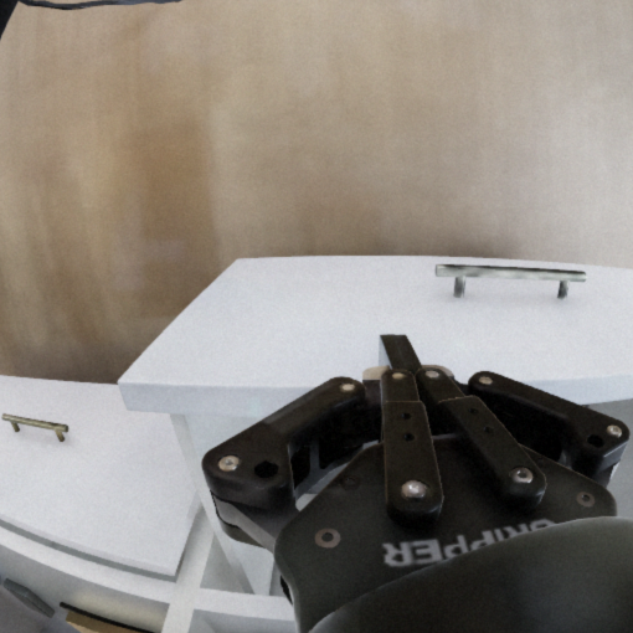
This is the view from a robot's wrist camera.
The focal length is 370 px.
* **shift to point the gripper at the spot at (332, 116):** 0.025 metres left, 0.171 metres up
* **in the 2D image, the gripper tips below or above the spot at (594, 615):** above
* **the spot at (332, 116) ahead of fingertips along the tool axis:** 0.334 metres
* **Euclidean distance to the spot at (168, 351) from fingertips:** 0.127 metres
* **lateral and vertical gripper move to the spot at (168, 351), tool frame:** 0.123 metres left, 0.011 metres down
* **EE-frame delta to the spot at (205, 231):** 0.202 metres left, 0.022 metres up, 0.348 metres forward
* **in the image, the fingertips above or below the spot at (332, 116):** below
